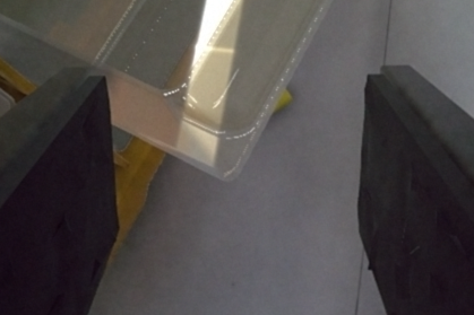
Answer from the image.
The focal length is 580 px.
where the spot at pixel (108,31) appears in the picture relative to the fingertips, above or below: above
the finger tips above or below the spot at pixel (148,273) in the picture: above
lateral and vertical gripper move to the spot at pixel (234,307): left 0.2 inches and down 6.2 inches
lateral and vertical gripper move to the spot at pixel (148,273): left 1.9 inches and down 5.9 inches
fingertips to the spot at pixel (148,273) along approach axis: 7.0 inches
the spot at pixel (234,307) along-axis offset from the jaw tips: 6.4 inches
